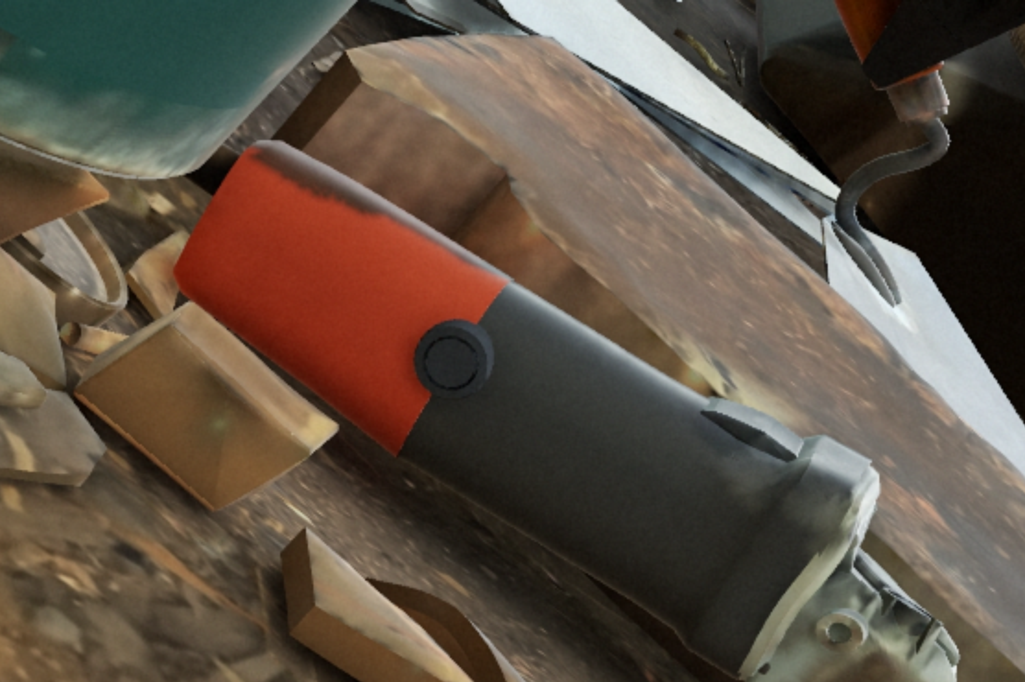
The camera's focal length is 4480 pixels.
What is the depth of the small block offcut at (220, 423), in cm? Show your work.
Real size ≈ 5.3 cm
Edges: (123, 339), (281, 475)
Apparent size = sqrt((281 - 123)^2 + (475 - 339)^2) = 208 px
Depth = focal length * real size / apparent size = 4480 * 5.3 / 208 = 114.2 cm
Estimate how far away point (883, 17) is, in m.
1.53
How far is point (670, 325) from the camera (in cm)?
131.3
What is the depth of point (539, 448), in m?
1.22
